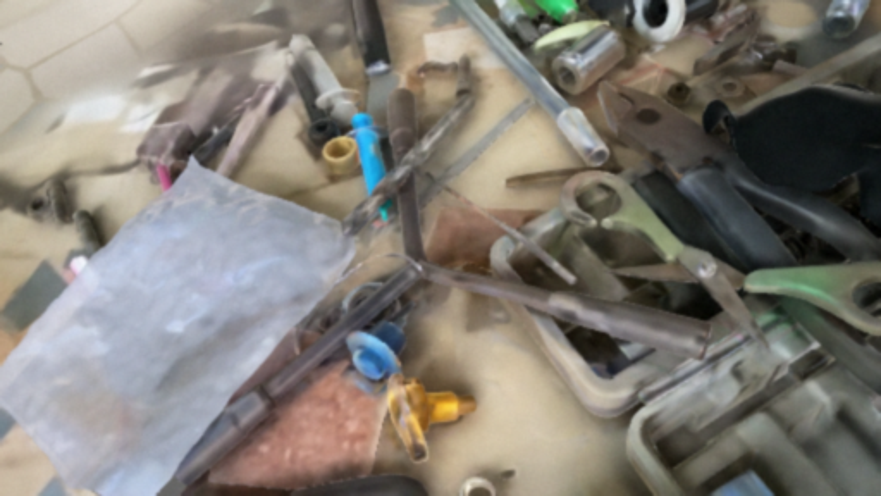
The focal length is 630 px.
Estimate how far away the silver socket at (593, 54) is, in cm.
36.2
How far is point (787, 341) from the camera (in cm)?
25.1
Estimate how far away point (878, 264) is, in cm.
23.3
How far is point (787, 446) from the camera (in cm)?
23.0
